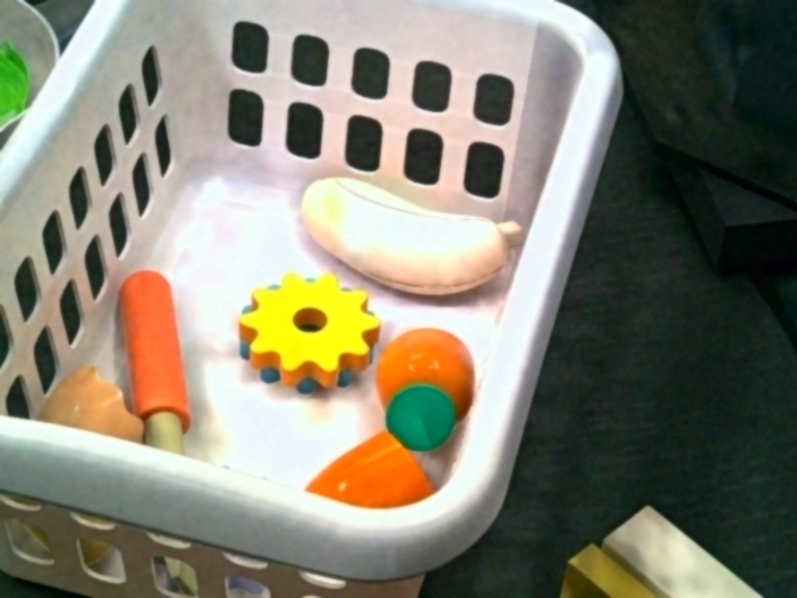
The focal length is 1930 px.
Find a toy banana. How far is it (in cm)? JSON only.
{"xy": [442, 246], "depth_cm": 75.5}
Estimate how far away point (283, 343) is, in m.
0.728
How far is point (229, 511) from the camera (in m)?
0.564
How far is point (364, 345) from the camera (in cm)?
72.9
